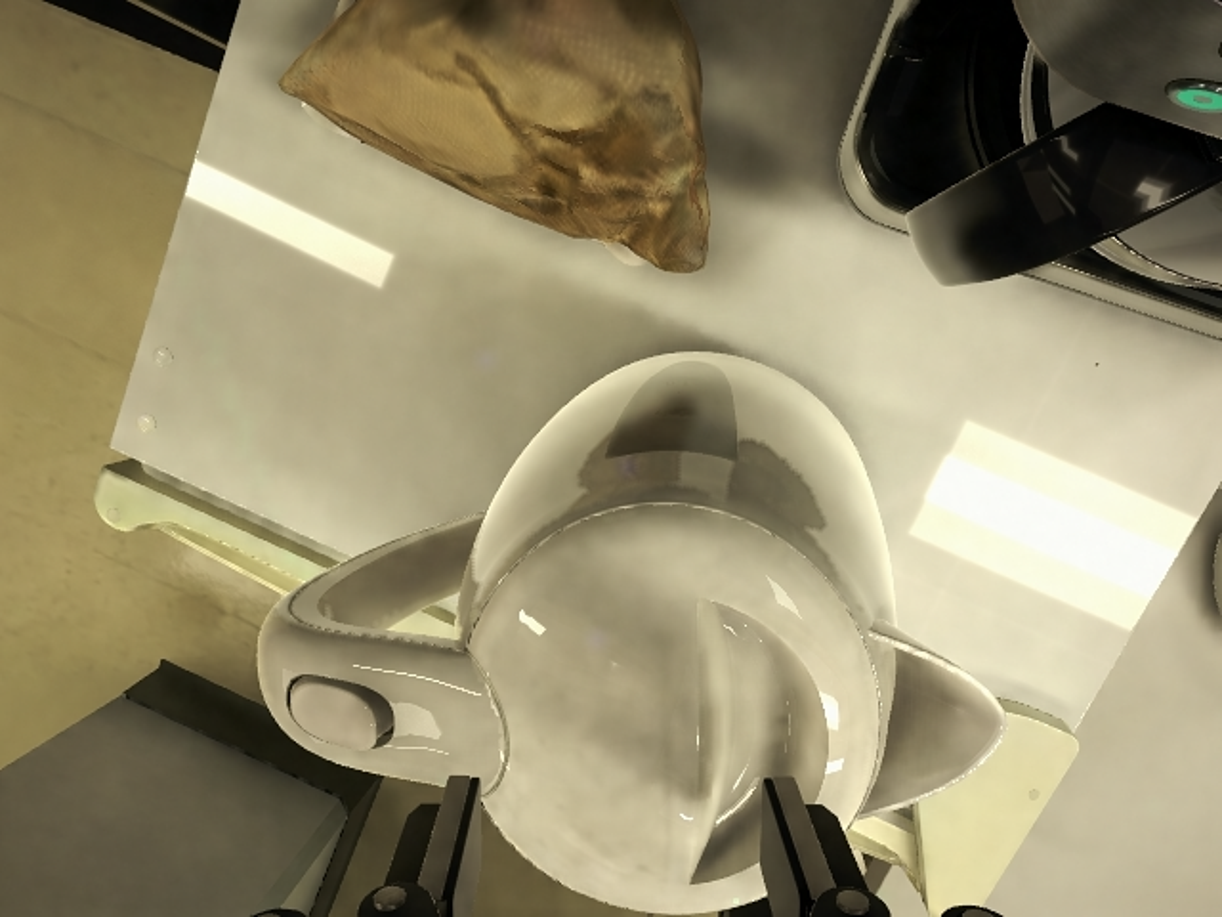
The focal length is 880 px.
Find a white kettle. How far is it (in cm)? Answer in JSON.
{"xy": [730, 566], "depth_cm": 20.2}
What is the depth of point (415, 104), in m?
0.33
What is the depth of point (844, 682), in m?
0.20
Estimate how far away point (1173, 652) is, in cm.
52.3
